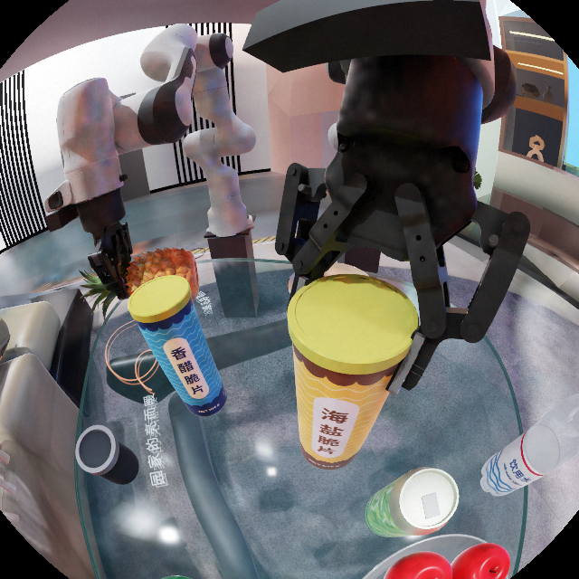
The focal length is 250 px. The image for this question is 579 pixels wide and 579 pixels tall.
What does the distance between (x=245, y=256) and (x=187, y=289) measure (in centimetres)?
68.4

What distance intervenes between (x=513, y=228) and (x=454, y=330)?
0.171 feet

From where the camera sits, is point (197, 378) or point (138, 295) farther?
point (197, 378)

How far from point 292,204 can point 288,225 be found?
14 millimetres

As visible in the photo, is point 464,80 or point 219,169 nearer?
point 464,80

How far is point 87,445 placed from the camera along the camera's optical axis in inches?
7.81

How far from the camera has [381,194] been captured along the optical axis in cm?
10.9

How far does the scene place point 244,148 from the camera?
0.71m

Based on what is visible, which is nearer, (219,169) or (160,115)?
(160,115)

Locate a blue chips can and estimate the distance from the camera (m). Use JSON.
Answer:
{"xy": [185, 336], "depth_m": 0.239}

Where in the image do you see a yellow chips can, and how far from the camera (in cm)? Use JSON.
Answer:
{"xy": [364, 347], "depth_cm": 10.6}

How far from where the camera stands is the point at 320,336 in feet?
0.38

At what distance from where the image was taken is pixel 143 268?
1.117 ft

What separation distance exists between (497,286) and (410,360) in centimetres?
5.4

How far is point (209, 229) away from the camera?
0.90m

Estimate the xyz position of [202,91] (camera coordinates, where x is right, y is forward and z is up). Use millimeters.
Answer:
(-257, 545, 581)

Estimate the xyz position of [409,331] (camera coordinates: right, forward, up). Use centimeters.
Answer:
(5.8, 11.1, -2.0)

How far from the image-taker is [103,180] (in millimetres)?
247

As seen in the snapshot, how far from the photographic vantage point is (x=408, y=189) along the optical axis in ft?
0.30

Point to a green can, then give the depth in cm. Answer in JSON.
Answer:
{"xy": [425, 492], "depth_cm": 13.7}

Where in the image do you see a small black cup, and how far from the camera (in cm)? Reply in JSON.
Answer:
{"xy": [109, 460], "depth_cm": 18.9}

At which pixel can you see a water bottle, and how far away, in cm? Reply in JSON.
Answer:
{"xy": [500, 469], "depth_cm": 16.0}
